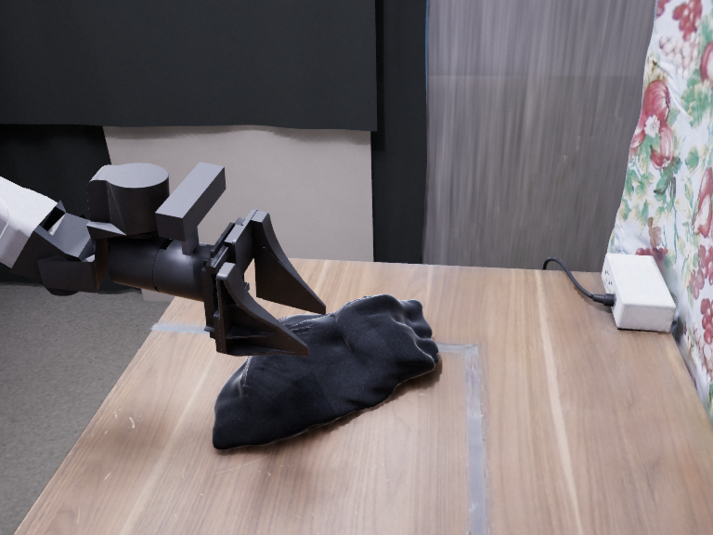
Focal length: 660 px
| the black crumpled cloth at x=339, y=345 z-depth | 84.0 centimetres |
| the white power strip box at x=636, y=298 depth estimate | 91.3 centimetres |
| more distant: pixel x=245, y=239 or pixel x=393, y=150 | pixel x=393, y=150 |
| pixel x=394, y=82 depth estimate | 208.3 centimetres |
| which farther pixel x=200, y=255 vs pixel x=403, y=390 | pixel x=403, y=390 |
